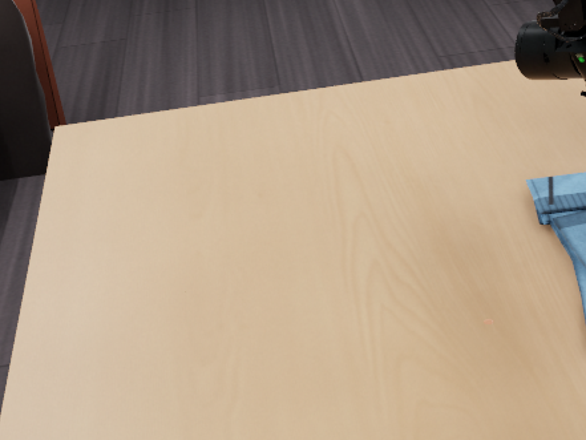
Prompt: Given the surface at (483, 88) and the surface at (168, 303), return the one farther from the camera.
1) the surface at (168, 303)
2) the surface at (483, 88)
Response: 2

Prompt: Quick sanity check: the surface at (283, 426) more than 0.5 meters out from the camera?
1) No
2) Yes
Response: 2

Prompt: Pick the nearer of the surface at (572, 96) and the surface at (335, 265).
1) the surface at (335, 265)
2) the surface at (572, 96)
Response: 1

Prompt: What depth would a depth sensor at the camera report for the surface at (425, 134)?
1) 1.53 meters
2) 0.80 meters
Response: 1

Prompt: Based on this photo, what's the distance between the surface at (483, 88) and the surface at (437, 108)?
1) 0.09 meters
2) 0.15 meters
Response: 1

